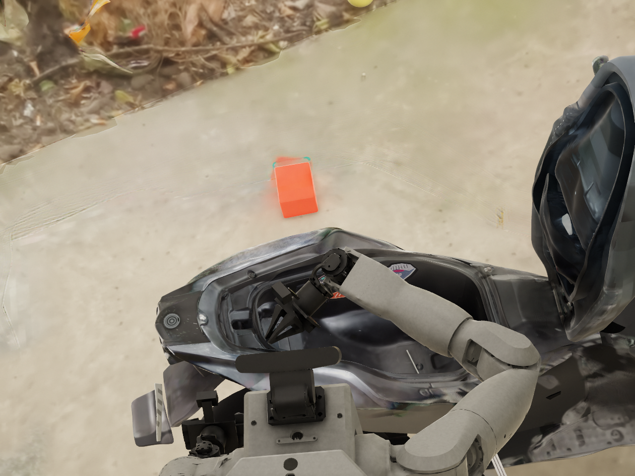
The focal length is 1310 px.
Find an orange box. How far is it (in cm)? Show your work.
Position in the image: (302, 190)
Edges: (291, 164), (300, 215)
Size in pixels = √((300 − 291)² + (215 − 164)²) = 52 px
Physical size ≈ 16.5 cm
Distance from the camera = focal length × physical size / size in pixels = 1310 × 16.5 / 52 = 415.7 cm
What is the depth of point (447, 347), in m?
2.640
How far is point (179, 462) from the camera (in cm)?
231.0
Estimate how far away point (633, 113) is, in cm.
245.3
